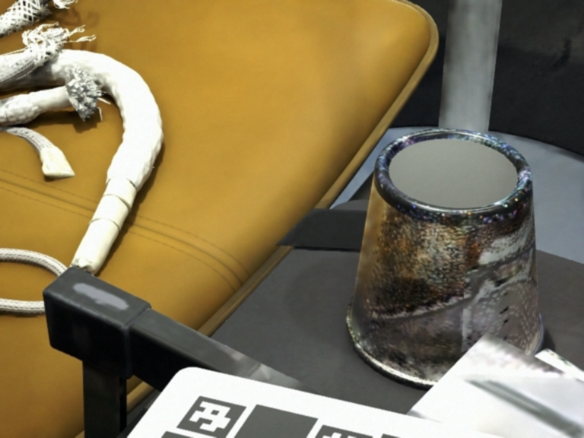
[request] From this vantage point, how far off is the white rope at (86, 87), in inches? Return JSON.
[reply] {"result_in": 31.0}
[request] Is the metal cup at (448, 267) more in the foreground than the long thin white cord at (24, 258)? Return JSON.
[reply] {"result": true}
[request] What depth does the camera see the point at (53, 401) at, in inches? Return JSON.
[reply] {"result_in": 24.3}
[request] I want to know how far the point at (439, 207) is from the camera. [inches] Return JSON.
[reply] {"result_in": 20.2}
[request] What is the depth value of the point at (366, 87), in inches? Return JSON.
[reply] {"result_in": 32.0}
